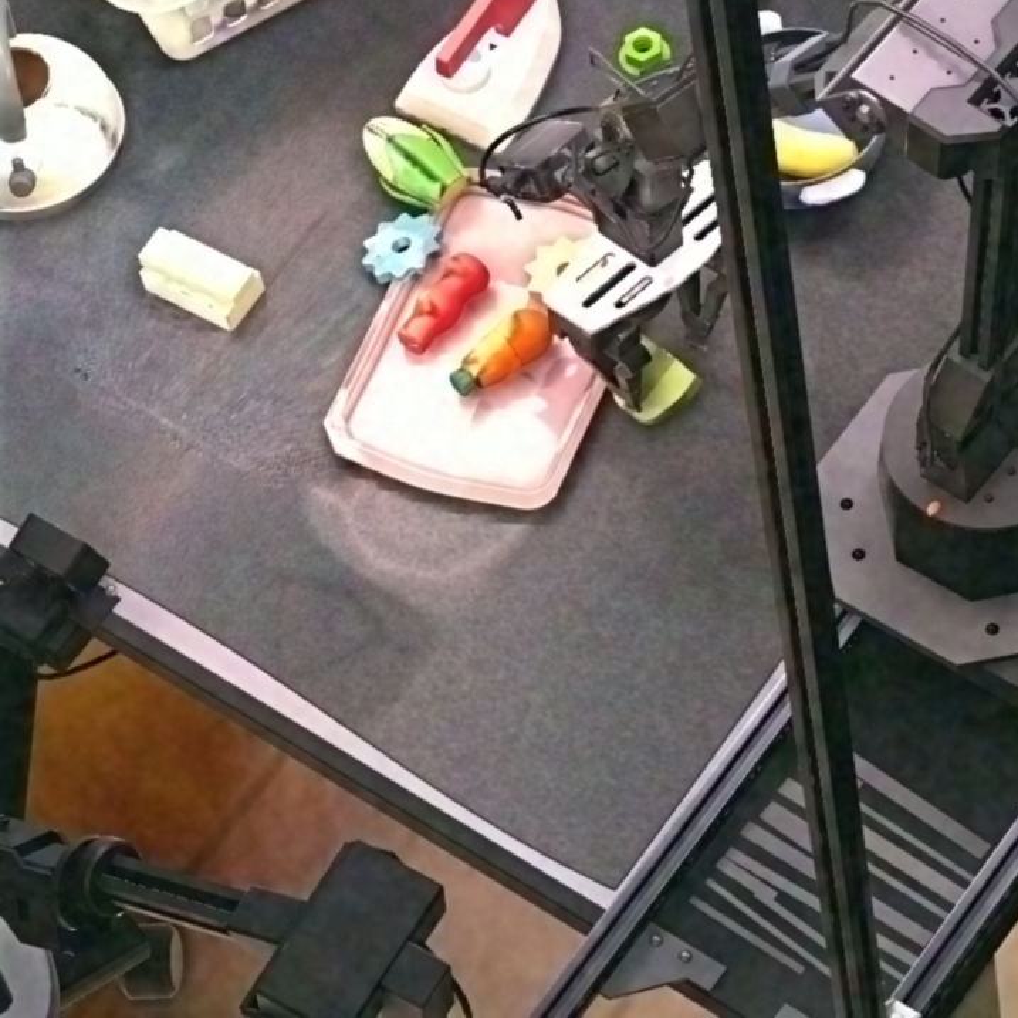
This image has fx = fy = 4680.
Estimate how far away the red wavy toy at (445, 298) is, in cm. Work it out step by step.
Real size ≈ 7.1 cm
Opposite edges: (404, 346), (479, 260)
Size in the image = √((479 − 404)² + (346 − 260)²) = 114 px
Distance from the camera = focal length × real size / size in the image = 4680 × 7.1 / 114 = 291.5 cm
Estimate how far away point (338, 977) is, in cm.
223.4
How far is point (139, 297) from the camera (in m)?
2.946
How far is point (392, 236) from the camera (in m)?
2.938
